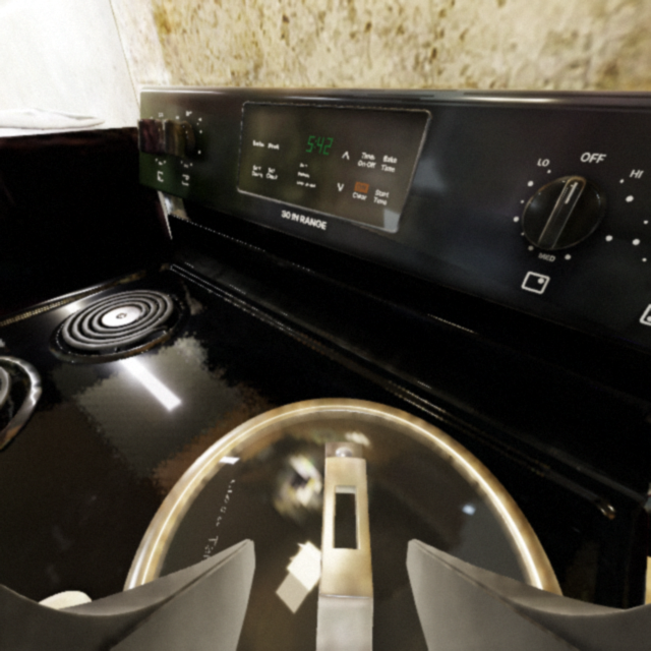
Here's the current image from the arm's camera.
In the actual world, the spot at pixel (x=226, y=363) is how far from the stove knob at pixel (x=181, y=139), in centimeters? ~31.3 centimeters
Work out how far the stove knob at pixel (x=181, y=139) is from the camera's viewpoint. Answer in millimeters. ~451 millimeters
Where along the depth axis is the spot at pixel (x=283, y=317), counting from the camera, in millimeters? ~497 millimeters
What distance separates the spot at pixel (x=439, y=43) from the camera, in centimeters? ~30.4 centimeters
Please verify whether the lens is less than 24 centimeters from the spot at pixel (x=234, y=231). no
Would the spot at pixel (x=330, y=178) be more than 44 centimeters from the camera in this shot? no
